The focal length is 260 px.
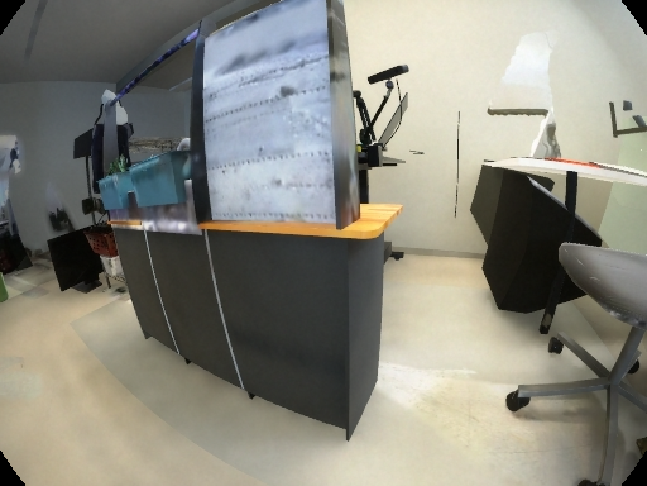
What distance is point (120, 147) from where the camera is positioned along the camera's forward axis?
1.228 meters

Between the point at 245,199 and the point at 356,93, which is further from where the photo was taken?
the point at 356,93

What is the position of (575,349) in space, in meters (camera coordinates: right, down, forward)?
(0.884, 0.374, 0.570)

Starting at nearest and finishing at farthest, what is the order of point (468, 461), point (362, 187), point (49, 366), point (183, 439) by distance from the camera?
point (468, 461) → point (183, 439) → point (49, 366) → point (362, 187)

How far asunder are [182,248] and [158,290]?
27.5 cm

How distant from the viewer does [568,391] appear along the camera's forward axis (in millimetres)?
434

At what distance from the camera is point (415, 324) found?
109.9cm

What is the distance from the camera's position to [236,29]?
41.7cm

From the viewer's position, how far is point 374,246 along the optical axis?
578 mm

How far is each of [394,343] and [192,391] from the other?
2.585 ft

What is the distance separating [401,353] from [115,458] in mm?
1048

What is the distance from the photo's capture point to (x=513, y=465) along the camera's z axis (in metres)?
0.373

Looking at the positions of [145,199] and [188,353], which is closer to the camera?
[145,199]

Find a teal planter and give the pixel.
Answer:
(161, 172)

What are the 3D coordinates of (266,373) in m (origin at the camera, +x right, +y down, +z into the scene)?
(-0.150, 0.341, 0.621)

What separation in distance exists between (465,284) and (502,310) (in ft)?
1.159

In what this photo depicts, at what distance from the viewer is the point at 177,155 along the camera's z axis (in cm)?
51.2

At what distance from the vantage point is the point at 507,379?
67.5cm
